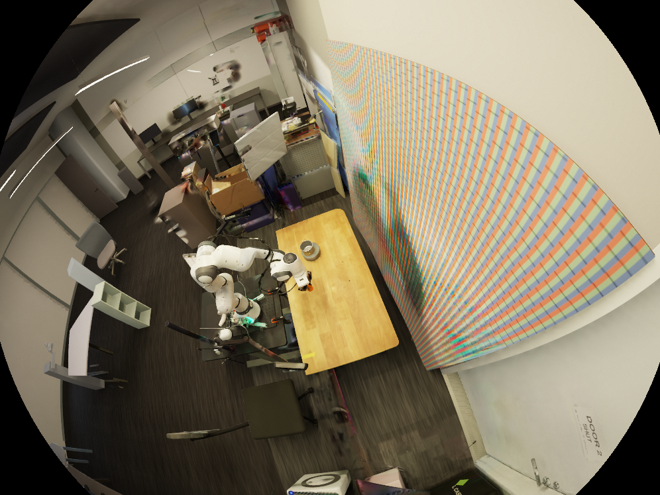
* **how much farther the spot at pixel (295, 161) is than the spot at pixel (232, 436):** 1.00 m
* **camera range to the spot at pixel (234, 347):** 1.50 m
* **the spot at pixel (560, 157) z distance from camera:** 0.27 m
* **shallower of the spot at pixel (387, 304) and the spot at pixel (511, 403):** The spot at pixel (511, 403)
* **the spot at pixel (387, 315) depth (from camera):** 1.41 m
